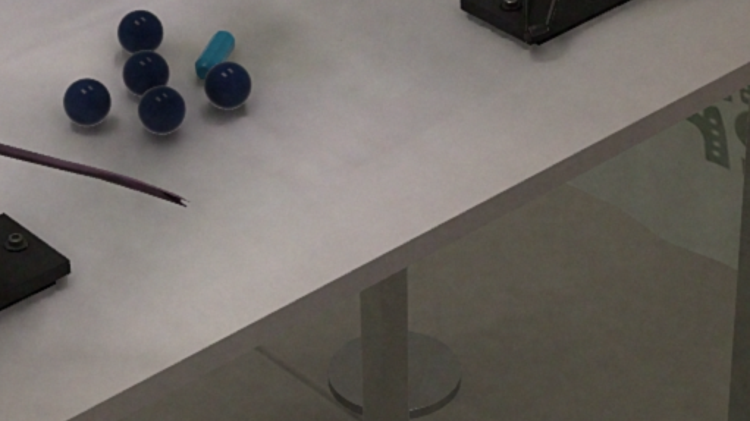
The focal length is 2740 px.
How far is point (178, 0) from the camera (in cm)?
206.1
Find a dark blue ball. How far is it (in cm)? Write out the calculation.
Location: (162, 107)
Endpoints: (162, 85), (162, 134)
Span in the image = 134 - 85 = 49 px
Physical span ~ 3.4 cm
Distance from the camera = focal length * physical span / span in the image = 2740 * 3.4 / 49 = 190.1 cm
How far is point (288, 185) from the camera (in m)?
1.842
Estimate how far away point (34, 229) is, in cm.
181.6
